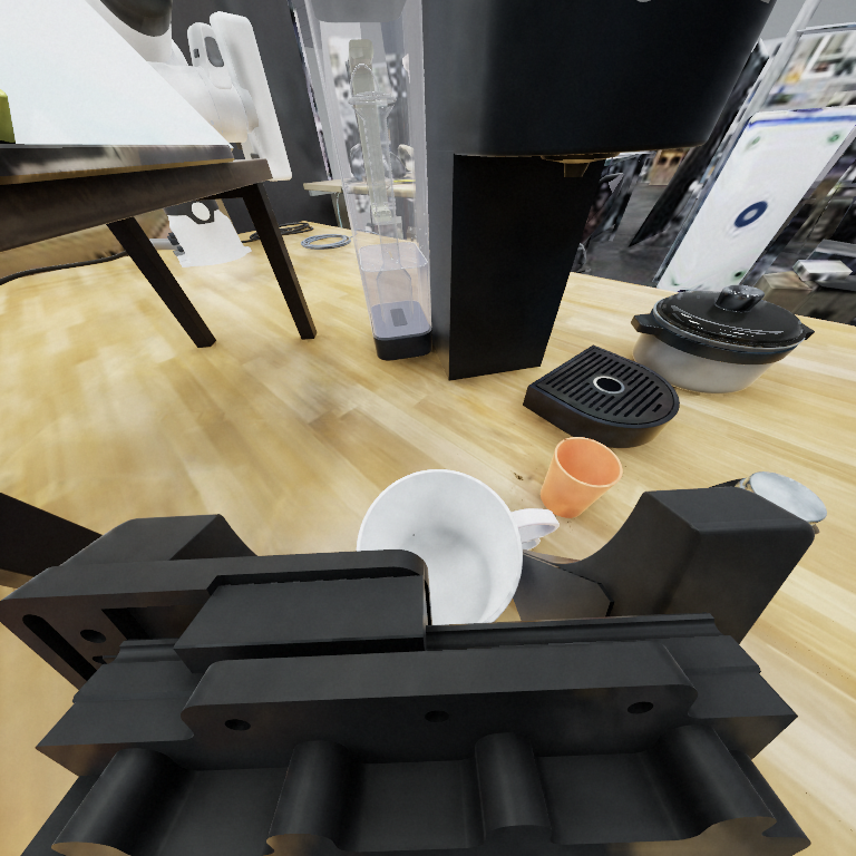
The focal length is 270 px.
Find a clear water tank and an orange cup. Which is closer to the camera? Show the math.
Clear water tank: at (396, 270), depth ≈ 28.4 cm
Orange cup: at (587, 477), depth ≈ 20.4 cm
Compare the depths: 20.4 < 28.4
Closer to the camera: orange cup
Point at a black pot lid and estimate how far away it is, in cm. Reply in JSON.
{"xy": [718, 315], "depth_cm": 26.4}
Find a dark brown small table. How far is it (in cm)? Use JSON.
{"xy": [85, 207], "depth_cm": 12.0}
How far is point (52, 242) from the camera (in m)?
0.762
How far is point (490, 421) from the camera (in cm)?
27.8
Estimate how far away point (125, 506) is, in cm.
22.7
